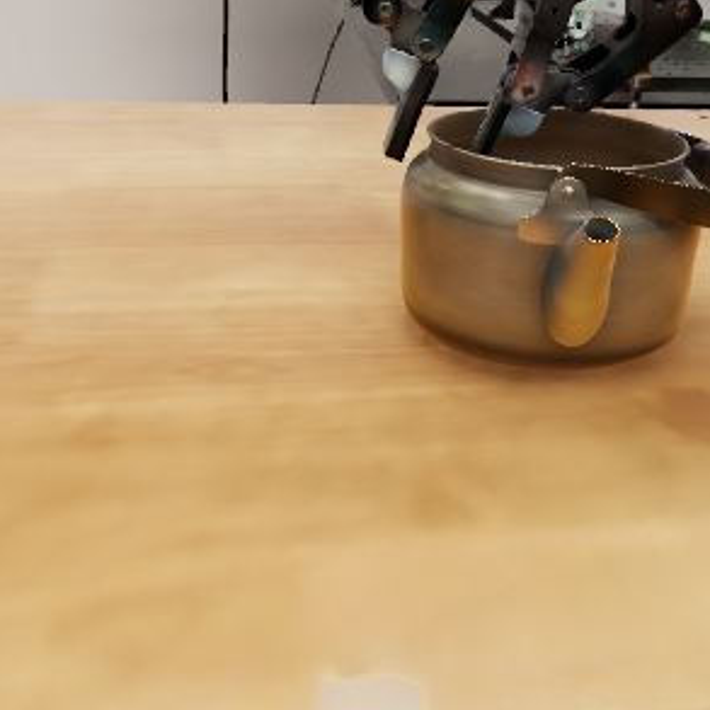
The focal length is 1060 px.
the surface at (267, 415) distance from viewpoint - 34 centimetres
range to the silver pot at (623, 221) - 34 centimetres
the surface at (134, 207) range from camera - 53 centimetres
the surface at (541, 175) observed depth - 34 centimetres
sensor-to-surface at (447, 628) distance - 25 centimetres
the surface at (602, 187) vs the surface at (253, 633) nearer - The surface at (253, 633)
